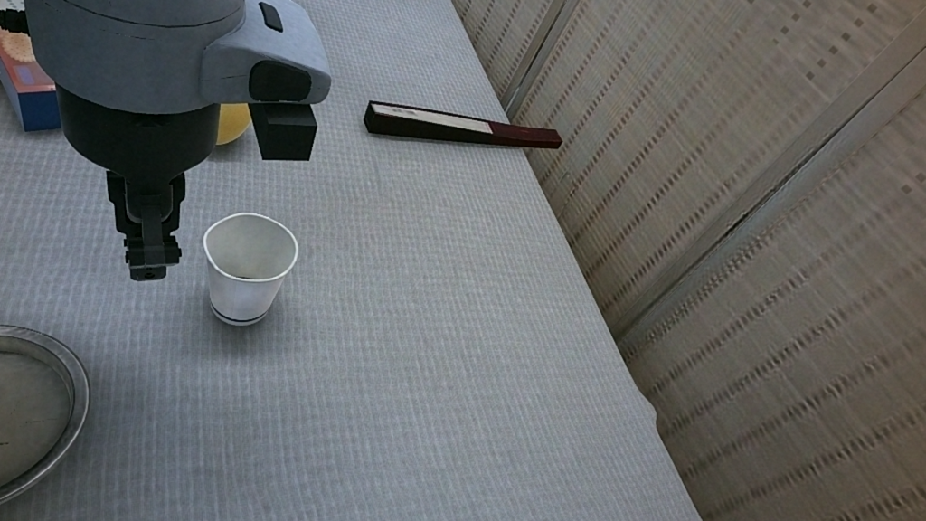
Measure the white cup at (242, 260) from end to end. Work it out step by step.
True size ≈ 9.9 cm
Edge pixels: (213, 311), (268, 217)
Apparent size = √((268 - 213)² + (311 - 217)²) = 109 px
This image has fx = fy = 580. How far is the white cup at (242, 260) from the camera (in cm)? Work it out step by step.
Depth = focal length × true size / apparent size = 580 × 9.9 / 109 = 52.7 cm
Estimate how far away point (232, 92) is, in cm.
28.2
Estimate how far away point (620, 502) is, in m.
0.57
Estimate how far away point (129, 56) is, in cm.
24.2
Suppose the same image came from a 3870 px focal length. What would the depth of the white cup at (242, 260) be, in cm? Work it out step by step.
Depth = focal length × true size / apparent size = 3870 × 9.9 / 109 = 351.5 cm
